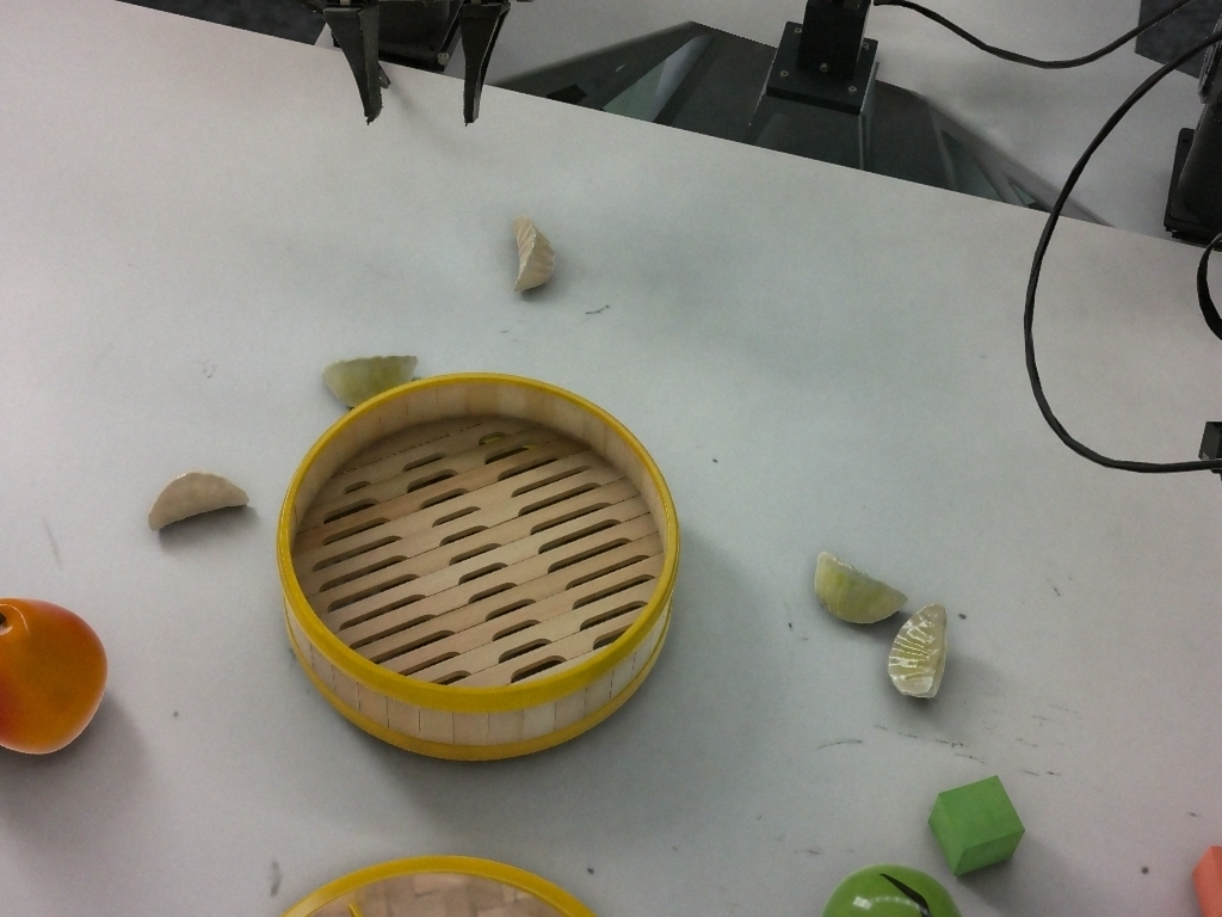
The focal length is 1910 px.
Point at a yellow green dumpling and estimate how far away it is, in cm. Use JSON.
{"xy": [926, 639], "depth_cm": 106.8}
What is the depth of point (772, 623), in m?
1.094
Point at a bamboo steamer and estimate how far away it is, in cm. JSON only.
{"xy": [481, 702], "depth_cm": 98.3}
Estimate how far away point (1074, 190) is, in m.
1.350
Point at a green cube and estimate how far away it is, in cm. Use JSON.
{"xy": [970, 835], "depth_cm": 98.5}
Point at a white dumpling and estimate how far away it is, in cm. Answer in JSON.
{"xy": [198, 499], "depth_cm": 110.6}
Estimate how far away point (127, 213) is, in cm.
125.6
